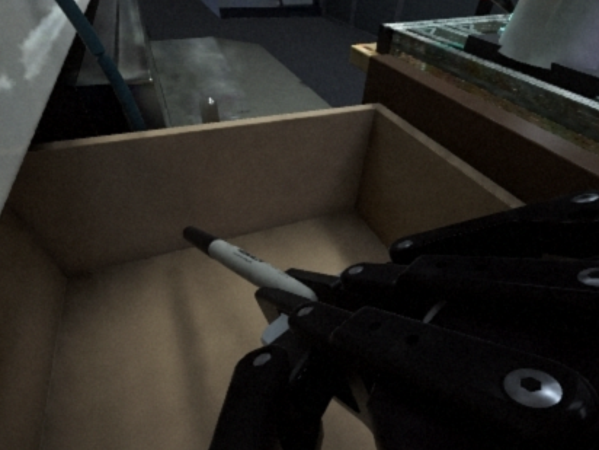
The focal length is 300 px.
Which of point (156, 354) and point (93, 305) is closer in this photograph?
point (156, 354)

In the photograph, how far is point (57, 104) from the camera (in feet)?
0.659

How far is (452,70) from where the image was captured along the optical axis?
0.409 meters

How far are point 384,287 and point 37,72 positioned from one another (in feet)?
0.573

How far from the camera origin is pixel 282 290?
11.0 cm

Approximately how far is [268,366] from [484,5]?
3.508ft

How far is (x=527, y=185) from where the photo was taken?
0.154m

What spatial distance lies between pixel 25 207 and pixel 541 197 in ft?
0.967

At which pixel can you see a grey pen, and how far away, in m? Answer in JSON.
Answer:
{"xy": [279, 280], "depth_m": 0.116}

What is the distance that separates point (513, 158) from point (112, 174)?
23.6 centimetres

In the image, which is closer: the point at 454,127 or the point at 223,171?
the point at 454,127

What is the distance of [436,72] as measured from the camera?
1.378 ft

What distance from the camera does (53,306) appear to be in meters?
0.203

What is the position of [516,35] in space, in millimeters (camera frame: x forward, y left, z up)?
(333, -232, 197)

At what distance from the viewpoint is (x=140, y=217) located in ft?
0.742

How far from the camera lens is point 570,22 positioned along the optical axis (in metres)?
0.292

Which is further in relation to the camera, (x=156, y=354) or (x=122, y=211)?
(x=122, y=211)

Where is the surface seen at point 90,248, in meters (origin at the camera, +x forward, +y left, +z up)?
(0.226, 0.155, -0.020)
